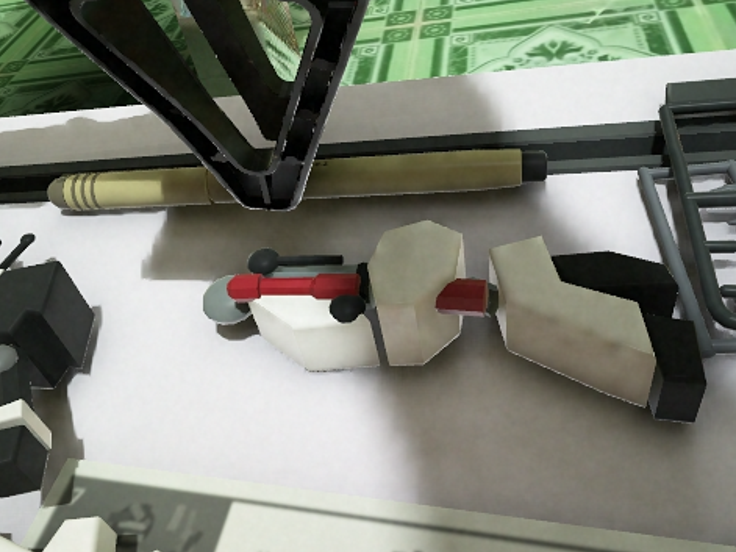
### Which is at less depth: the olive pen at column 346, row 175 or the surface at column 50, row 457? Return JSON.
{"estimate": "surface at column 50, row 457"}

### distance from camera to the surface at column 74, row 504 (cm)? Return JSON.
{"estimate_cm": 11.7}

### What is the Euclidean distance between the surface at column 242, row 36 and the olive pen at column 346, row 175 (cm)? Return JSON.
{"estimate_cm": 4.0}

